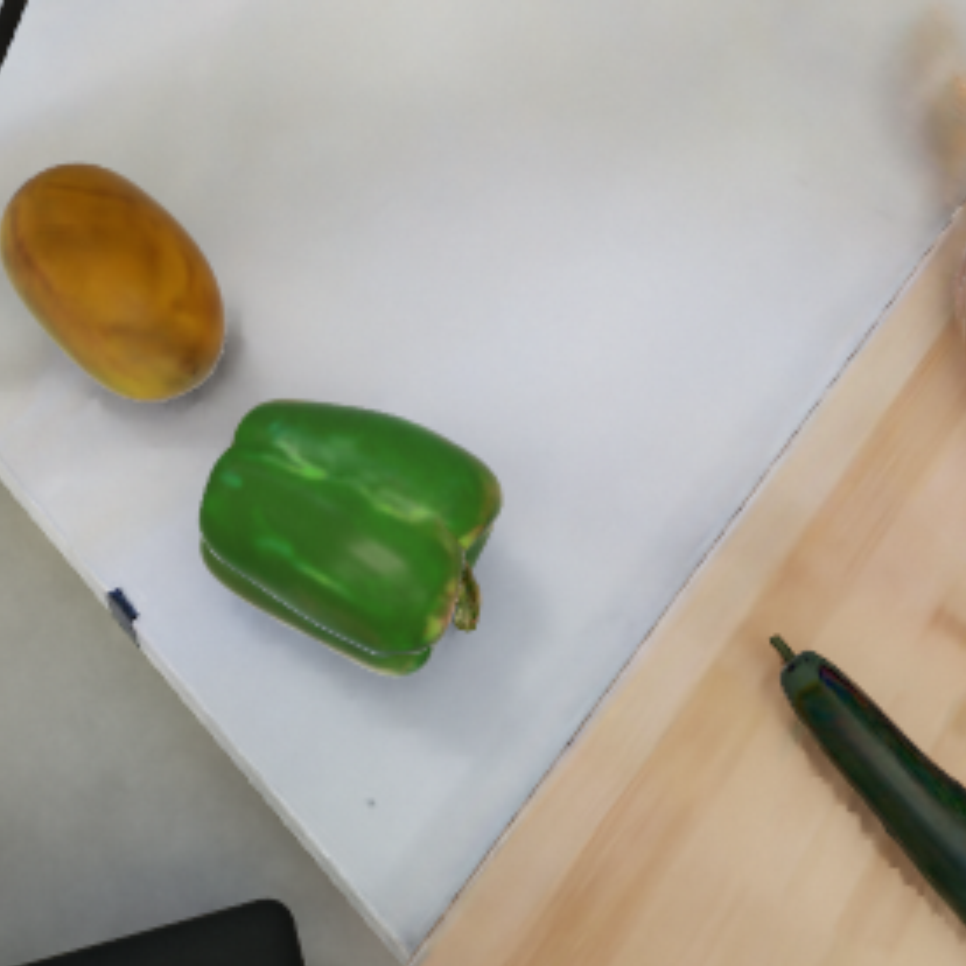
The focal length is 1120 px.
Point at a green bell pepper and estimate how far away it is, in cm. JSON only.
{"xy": [355, 565], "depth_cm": 31.9}
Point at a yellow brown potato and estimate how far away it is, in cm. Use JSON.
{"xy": [148, 344], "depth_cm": 36.7}
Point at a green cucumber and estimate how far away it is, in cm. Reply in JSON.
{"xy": [946, 838], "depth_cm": 31.8}
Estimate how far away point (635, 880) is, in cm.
33.5
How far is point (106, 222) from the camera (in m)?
0.369
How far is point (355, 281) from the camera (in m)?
0.442
